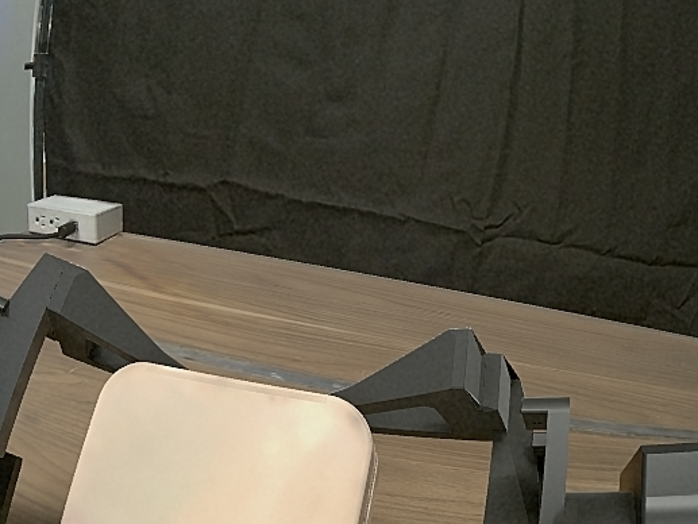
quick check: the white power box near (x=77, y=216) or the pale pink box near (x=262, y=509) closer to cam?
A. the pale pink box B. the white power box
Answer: A
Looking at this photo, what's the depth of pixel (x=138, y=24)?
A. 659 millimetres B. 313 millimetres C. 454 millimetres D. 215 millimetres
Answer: A
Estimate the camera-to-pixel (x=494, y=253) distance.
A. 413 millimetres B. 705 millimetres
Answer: B
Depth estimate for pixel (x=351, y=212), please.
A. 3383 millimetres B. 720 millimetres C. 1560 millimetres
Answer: B
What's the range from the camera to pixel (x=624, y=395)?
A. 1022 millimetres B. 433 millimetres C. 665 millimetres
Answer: B
